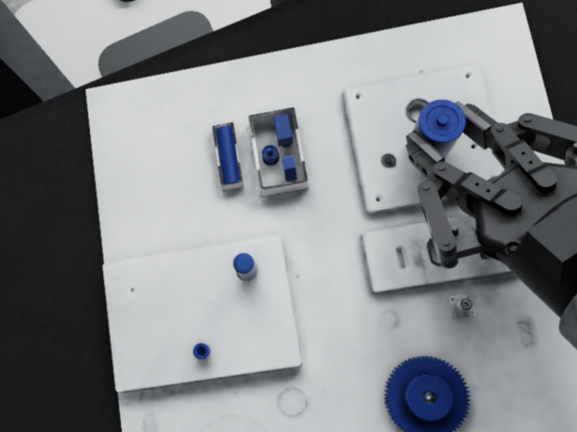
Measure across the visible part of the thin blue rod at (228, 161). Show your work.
Physical size ~ 5.0 cm
Opposite edges: (223, 126), (232, 182)
Size in pixels = sqrt((232 - 223)**2 + (182 - 126)**2) = 57 px
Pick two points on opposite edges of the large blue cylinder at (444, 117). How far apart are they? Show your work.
Physical size ~ 3.4 cm
Opposite edges: (428, 142), (454, 103)
Size in pixels = sqrt((454 - 428)**2 + (142 - 103)**2) = 47 px
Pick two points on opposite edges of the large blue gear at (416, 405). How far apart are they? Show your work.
Physical size ~ 6.1 cm
Opposite edges: (394, 422), (458, 374)
Size in pixels = sqrt((458 - 394)**2 + (422 - 374)**2) = 80 px
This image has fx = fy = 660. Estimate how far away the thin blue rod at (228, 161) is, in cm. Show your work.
Distance from the camera = focal length * physical size / size in pixels = 660 * 5.0 / 57 = 57.9 cm
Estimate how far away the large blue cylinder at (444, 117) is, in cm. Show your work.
Distance from the camera = focal length * physical size / size in pixels = 660 * 3.4 / 47 = 47.7 cm
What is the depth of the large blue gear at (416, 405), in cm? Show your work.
Distance from the camera = focal length * physical size / size in pixels = 660 * 6.1 / 80 = 50.3 cm
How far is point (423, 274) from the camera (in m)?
0.516
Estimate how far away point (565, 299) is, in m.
0.384
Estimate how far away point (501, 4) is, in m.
0.563
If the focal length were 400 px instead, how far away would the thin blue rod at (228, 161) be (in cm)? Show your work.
Distance from the camera = focal length * physical size / size in pixels = 400 * 5.0 / 57 = 35.1 cm
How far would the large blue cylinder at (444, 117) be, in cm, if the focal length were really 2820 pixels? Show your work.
Distance from the camera = focal length * physical size / size in pixels = 2820 * 3.4 / 47 = 204.0 cm
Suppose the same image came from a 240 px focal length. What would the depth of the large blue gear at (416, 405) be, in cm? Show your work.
Distance from the camera = focal length * physical size / size in pixels = 240 * 6.1 / 80 = 18.3 cm
